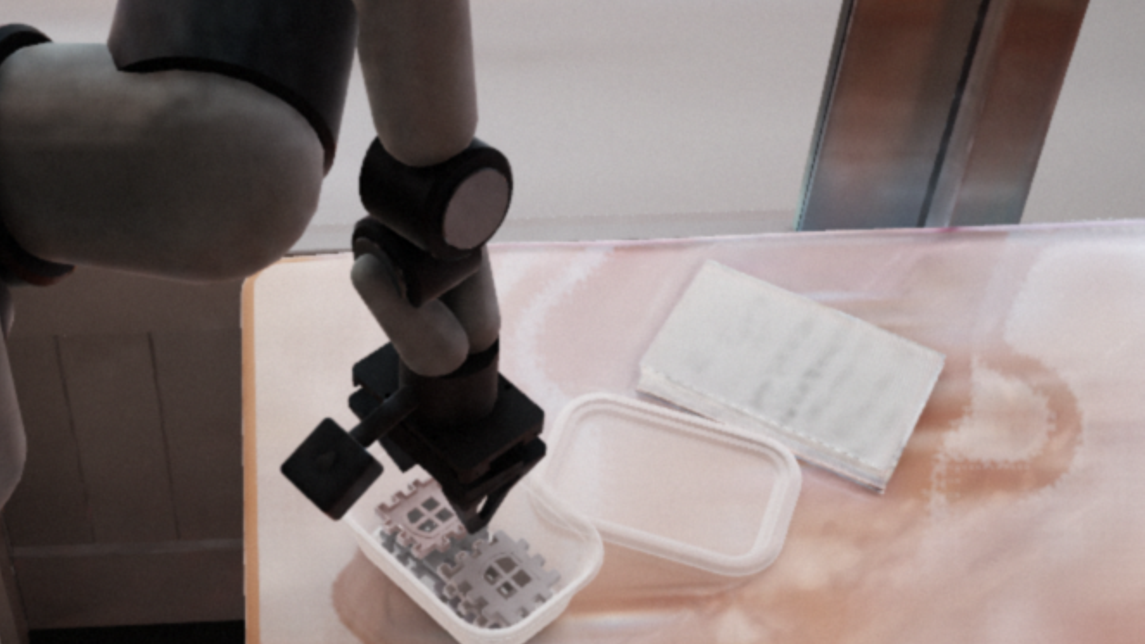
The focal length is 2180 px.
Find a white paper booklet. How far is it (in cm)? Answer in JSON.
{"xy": [722, 337], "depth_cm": 146.4}
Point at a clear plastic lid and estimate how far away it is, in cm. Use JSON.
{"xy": [619, 463], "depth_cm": 141.0}
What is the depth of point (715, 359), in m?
1.45
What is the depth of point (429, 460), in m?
1.26
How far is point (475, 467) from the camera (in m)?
1.23
